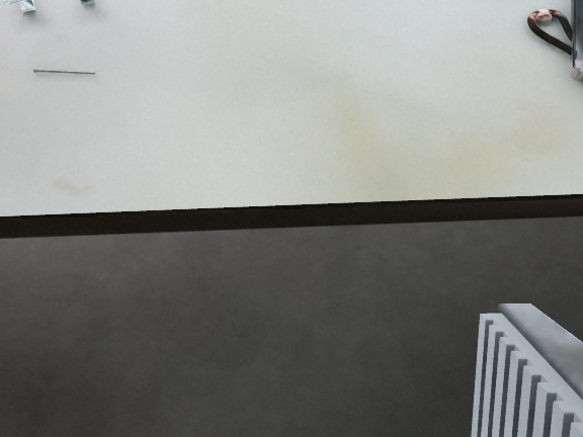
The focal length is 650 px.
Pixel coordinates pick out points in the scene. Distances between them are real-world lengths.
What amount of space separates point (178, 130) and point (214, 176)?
5.3cm

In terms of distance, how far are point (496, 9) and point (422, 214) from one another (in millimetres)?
228

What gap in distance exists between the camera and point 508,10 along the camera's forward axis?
1.883 feet

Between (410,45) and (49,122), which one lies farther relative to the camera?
(410,45)

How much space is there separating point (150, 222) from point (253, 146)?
3.71 inches

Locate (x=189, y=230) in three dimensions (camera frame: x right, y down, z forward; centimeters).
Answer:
(-7.3, 0.8, 46.5)

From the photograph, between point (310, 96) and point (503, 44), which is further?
point (503, 44)

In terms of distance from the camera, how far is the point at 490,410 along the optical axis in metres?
0.088

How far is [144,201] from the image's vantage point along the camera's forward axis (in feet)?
1.477

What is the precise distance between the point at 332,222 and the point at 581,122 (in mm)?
207

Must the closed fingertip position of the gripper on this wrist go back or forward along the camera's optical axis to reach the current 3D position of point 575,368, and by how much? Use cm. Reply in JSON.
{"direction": "back", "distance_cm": 3.4}

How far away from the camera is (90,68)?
1.728ft

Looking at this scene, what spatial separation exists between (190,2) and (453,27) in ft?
0.758

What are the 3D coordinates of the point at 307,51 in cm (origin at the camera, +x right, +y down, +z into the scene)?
(1.3, -13.9, 54.1)

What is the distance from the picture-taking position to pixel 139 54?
0.537 metres

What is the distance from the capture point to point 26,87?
513mm

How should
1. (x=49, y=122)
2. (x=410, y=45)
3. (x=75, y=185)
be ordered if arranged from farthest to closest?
(x=410, y=45) > (x=49, y=122) > (x=75, y=185)

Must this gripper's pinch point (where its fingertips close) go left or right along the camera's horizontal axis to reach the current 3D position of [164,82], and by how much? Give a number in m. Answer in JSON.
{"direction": "left", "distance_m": 0.087}

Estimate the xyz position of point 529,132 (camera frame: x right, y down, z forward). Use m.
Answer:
(0.179, -0.065, 0.492)

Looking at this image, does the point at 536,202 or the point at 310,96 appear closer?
the point at 536,202

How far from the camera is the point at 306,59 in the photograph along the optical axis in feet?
1.757

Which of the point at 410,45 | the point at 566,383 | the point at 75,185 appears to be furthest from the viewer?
the point at 410,45

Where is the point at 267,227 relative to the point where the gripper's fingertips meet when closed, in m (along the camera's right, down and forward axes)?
(-0.002, -0.015, 0.361)

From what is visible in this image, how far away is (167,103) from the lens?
0.505 metres

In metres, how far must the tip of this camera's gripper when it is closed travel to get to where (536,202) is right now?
0.403

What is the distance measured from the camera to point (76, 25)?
1.828 ft

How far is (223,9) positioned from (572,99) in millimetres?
300
